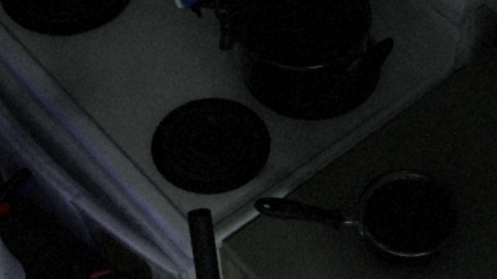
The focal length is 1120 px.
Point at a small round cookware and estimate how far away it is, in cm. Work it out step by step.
Location: (403, 196)
Endpoints: (359, 213), (459, 213)
Span in pixels = 459 − 359 = 100 px
Real span ≈ 14.9 cm
Distance from the camera = focal length × real span ÷ span in pixels = 1120 × 14.9 ÷ 100 = 166.9 cm
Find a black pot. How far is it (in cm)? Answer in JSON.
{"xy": [330, 84], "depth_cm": 181.7}
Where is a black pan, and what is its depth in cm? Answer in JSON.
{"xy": [308, 211], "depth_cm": 164.3}
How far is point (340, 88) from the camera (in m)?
1.84
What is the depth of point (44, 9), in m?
1.95
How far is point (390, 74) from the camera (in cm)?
192.3
